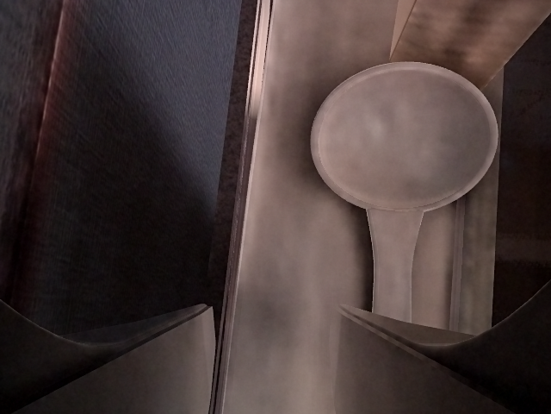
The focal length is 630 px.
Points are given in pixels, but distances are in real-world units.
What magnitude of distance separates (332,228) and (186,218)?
430 mm

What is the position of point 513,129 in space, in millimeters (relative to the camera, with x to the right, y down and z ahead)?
(55, -18, 144)

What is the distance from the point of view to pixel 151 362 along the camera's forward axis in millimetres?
71

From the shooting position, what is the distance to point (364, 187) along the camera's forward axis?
14.2 cm

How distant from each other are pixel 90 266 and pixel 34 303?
0.210ft

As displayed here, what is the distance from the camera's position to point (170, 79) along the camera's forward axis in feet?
1.416

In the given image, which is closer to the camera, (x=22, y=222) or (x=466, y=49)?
(x=466, y=49)

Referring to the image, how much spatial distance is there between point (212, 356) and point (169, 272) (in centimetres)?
39.0

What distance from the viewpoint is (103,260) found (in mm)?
315

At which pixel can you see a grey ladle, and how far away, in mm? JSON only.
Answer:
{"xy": [413, 139], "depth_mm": 144}

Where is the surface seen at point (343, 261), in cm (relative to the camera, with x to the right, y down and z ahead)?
(1.5, 1.2, 14.3)

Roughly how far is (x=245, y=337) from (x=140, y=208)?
25.6 centimetres

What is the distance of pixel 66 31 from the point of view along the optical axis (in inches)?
9.21

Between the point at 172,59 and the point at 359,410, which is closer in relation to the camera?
the point at 359,410

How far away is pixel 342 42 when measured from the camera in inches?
5.98

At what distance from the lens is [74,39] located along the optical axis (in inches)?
9.55

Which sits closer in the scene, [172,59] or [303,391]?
[303,391]

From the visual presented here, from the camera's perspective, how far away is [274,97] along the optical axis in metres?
0.150
